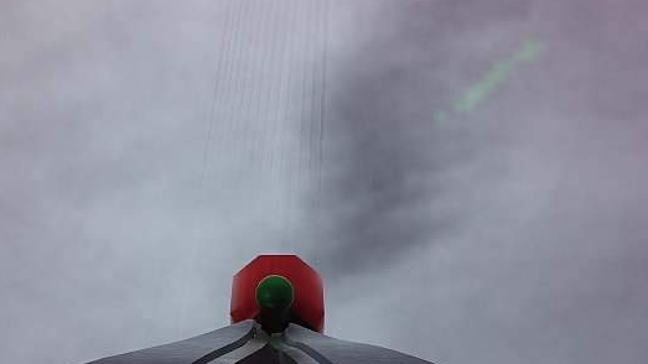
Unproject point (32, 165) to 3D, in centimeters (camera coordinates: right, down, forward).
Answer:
(-6.0, -0.3, 18.6)

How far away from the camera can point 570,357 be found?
22.1 cm

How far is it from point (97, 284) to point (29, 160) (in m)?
0.034

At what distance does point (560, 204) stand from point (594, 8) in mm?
44

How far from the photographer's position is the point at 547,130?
0.186 meters

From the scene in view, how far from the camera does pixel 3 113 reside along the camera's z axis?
0.588 feet

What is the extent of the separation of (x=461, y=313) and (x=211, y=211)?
0.063m

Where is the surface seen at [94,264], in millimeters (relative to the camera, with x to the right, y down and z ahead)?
(-51, 18, 201)

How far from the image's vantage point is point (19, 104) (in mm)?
178

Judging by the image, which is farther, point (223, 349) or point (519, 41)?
point (519, 41)

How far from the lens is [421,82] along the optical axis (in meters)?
0.179

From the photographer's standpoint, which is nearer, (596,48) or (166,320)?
(596,48)

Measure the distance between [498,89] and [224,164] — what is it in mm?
57

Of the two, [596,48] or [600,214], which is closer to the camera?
[596,48]

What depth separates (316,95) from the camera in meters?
0.180

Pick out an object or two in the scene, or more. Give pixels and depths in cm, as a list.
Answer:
- pole (275, 310): 12.6 cm

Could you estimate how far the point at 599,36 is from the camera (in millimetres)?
175

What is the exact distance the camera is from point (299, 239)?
0.653 feet
